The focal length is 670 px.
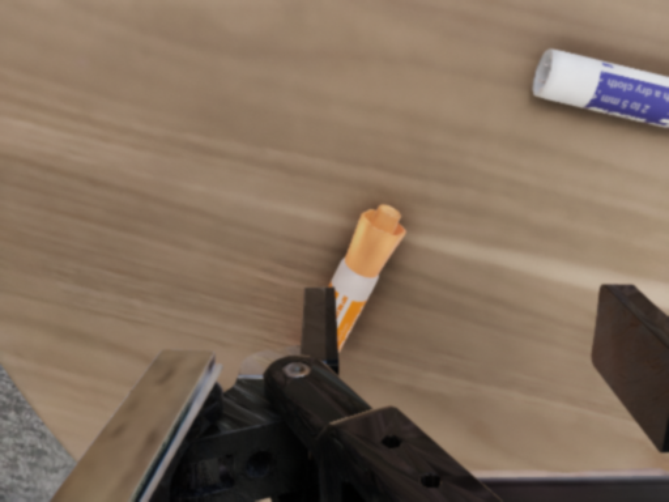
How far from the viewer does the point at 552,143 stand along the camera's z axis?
0.867ft

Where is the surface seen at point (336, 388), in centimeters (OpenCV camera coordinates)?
(0.0, 2.2, 10.9)

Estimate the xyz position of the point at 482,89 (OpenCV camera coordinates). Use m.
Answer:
(0.057, -0.061, 0.255)

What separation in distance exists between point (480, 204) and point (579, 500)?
0.199 meters

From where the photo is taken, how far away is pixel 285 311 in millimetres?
305

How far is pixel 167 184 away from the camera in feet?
0.908

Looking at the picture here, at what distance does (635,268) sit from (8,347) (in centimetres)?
29.0

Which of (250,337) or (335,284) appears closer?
(335,284)

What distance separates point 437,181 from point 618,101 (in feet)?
0.240

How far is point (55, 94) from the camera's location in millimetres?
260

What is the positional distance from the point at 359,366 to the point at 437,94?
0.134m

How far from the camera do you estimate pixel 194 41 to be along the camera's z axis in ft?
0.816

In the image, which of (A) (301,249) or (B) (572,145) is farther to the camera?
(A) (301,249)

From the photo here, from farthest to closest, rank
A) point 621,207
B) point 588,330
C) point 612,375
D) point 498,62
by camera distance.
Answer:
point 588,330, point 621,207, point 498,62, point 612,375

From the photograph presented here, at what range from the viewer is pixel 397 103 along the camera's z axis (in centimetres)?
25.8

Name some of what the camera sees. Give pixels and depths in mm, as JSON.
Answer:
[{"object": "blue marker", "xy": [582, 80], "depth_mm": 235}]

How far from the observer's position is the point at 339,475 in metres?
0.092

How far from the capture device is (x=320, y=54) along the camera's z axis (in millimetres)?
250
